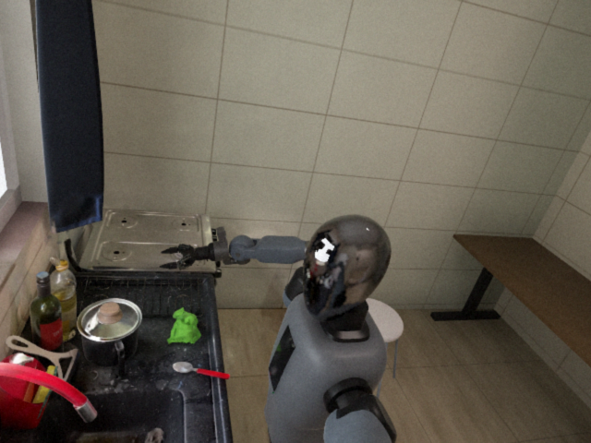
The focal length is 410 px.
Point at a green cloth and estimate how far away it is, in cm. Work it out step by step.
Position in the image: (186, 326)
Endpoints: (184, 311), (184, 343)
Size in pixels = 343 − 311 = 32 px
Real size ≈ 10.6 cm
Distance = focal length × real size / size in pixels = 410 × 10.6 / 32 = 135.8 cm
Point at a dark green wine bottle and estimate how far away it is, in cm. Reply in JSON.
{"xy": [45, 310], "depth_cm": 107.5}
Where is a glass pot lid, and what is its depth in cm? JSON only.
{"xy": [127, 316], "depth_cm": 121.6}
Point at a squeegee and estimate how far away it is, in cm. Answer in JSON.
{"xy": [58, 355], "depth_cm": 112.9}
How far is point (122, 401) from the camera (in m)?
1.149
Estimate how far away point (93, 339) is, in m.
1.130
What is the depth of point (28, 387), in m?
0.970
